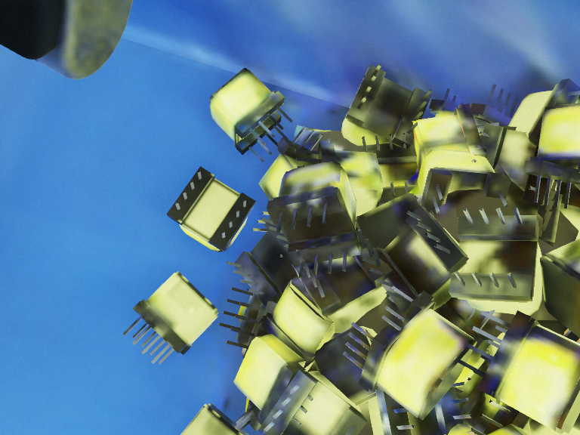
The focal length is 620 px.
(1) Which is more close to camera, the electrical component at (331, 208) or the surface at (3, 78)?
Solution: The electrical component at (331, 208)
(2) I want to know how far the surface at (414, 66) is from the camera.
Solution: 6.9 inches
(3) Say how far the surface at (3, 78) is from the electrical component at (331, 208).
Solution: 4.9 inches
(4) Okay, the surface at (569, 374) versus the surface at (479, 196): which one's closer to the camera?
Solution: The surface at (569, 374)
